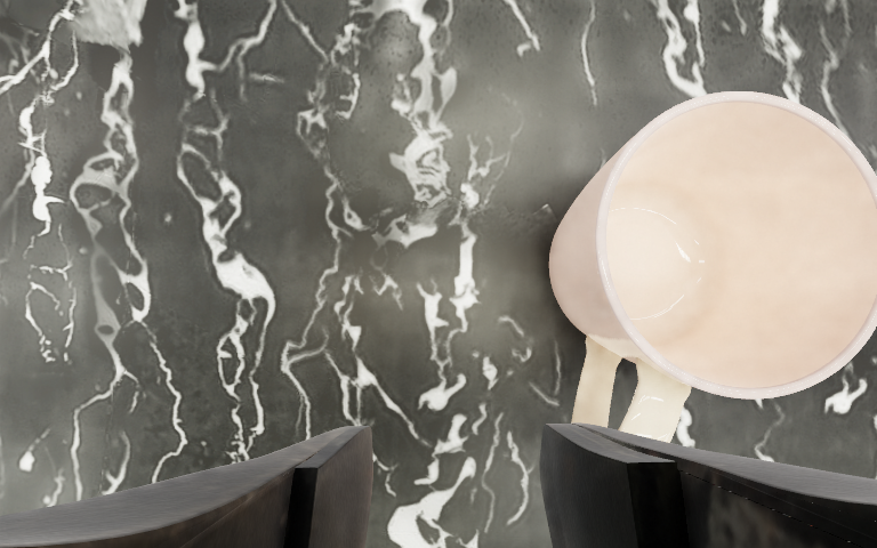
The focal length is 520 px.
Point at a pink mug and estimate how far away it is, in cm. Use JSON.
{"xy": [709, 201], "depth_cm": 22.1}
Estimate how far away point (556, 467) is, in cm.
8.3
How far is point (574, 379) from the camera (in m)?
0.238
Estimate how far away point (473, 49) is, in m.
0.247
